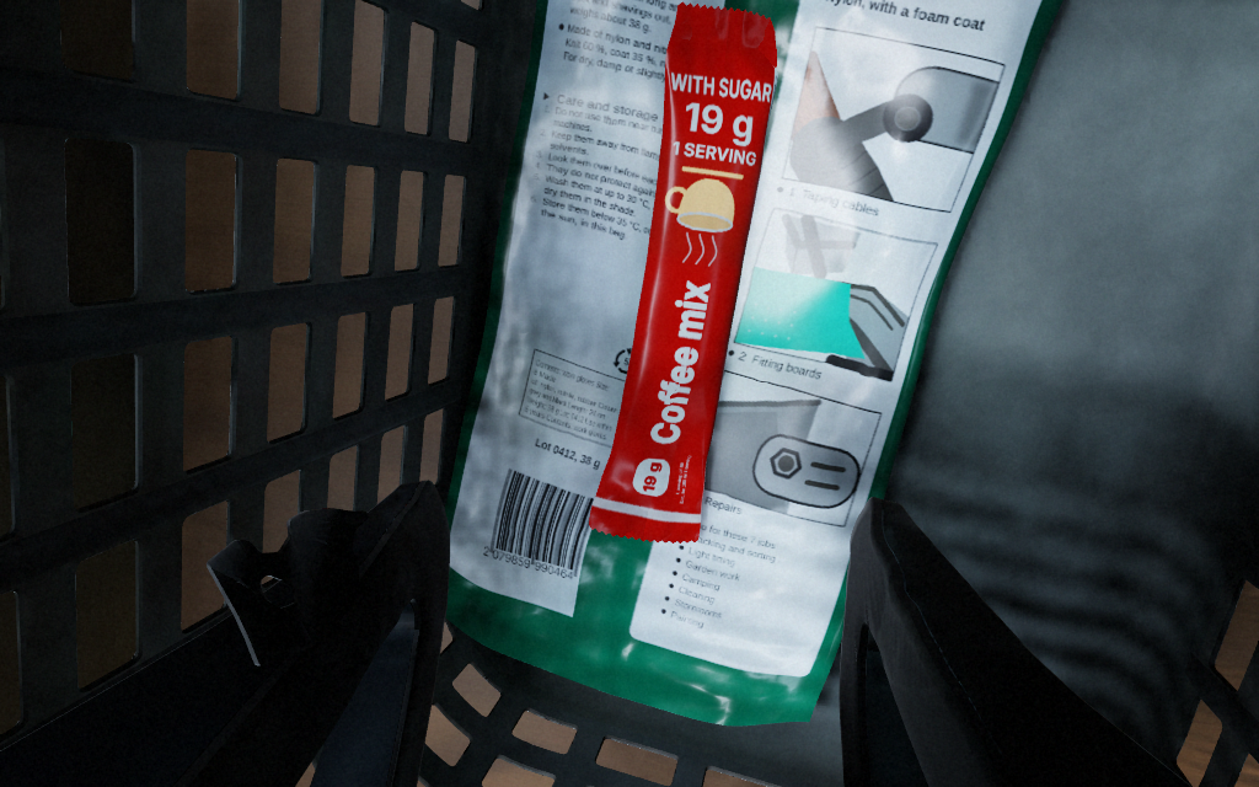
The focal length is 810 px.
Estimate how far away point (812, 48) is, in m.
0.22
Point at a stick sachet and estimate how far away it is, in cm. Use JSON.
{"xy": [707, 262], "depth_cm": 23.2}
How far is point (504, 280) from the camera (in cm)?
24.7
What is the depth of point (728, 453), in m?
0.25
